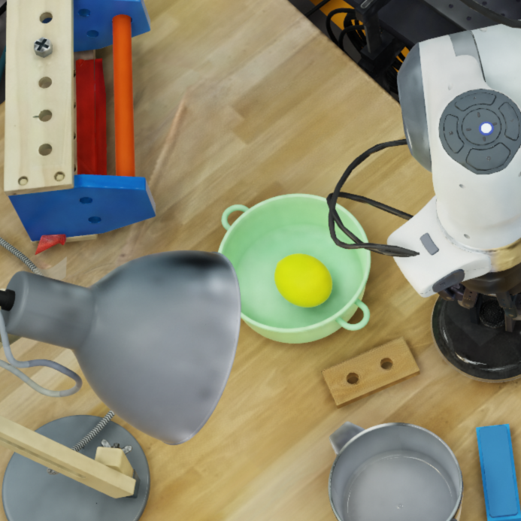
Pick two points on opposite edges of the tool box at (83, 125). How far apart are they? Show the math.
Actual size ~ 13.6 cm
Edges: (4, 125), (133, 125)
Size in pixels = 133 - 4 = 129 px
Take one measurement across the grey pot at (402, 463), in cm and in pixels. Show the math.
Actual size ~ 12.6 cm
Edges: (328, 492), (463, 492)
Size in pixels = 463 - 328 = 135 px
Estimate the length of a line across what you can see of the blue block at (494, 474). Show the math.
Actual size ~ 3.2 cm
Edges: (481, 476), (515, 472)
Size in pixels = sqrt((515 - 481)**2 + (476 - 472)**2) = 34 px
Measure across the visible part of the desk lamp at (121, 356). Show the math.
Actual size ~ 11.9 cm
Edges: (110, 271), (131, 425)
Size in pixels = sqrt((131 - 110)**2 + (425 - 271)**2) = 155 px
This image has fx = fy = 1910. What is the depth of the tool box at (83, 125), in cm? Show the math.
Distance = focal length * actual size / size in pixels = 1910 * 13.6 / 129 = 201.4 cm
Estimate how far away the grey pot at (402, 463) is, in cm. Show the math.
Distance = focal length * actual size / size in pixels = 1910 * 12.6 / 135 = 178.3 cm
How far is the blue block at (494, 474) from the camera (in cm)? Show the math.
Distance = focal length * actual size / size in pixels = 1910 * 3.2 / 34 = 179.8 cm
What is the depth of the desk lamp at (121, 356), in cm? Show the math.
Distance = focal length * actual size / size in pixels = 1910 * 11.9 / 155 = 146.6 cm
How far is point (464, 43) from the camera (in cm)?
161.5
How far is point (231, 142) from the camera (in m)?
2.039
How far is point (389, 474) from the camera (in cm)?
184.0
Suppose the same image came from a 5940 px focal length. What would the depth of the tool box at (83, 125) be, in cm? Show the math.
Distance = focal length * actual size / size in pixels = 5940 * 13.6 / 129 = 626.2 cm
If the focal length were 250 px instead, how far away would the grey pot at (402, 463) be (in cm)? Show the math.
Distance = focal length * actual size / size in pixels = 250 * 12.6 / 135 = 23.3 cm
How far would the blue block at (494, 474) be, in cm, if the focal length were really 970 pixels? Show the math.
Distance = focal length * actual size / size in pixels = 970 * 3.2 / 34 = 91.3 cm
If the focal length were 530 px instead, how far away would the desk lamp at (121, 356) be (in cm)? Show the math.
Distance = focal length * actual size / size in pixels = 530 * 11.9 / 155 = 40.7 cm
